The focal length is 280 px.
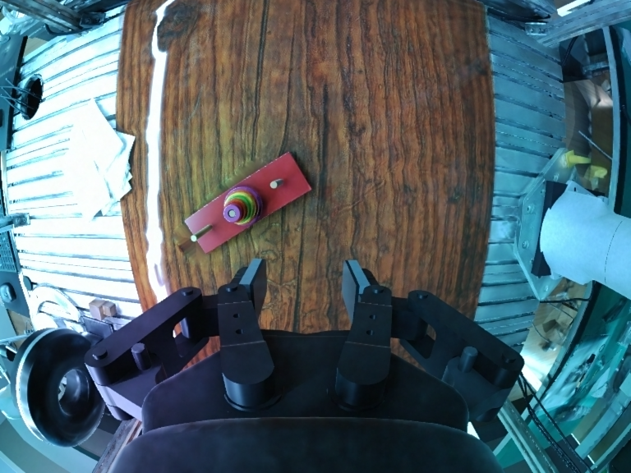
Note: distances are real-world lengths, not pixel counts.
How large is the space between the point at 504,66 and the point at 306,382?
1.695 ft

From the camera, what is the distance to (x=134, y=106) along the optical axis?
12.92 inches

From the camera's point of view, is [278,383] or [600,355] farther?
[600,355]

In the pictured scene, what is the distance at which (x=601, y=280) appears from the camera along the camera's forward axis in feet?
0.812

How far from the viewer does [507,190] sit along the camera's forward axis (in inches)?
14.76

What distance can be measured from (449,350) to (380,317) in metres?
0.029

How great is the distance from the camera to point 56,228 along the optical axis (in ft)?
1.229

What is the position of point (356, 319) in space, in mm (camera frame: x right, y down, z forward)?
(13, 26, 82)

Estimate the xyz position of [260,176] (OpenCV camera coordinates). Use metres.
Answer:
(-0.073, -0.079, 0.353)

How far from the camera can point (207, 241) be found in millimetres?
374

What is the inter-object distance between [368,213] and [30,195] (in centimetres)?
68.0

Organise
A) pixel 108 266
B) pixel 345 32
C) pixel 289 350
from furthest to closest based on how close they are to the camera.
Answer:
pixel 108 266 > pixel 345 32 > pixel 289 350

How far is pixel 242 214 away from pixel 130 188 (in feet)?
0.697

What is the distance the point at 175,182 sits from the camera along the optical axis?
363mm

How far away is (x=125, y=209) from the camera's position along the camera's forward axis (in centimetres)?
37.0

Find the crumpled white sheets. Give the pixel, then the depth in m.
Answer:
(93, 121), 0.315 m

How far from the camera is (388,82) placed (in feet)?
1.089

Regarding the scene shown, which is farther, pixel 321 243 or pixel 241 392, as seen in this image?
pixel 321 243
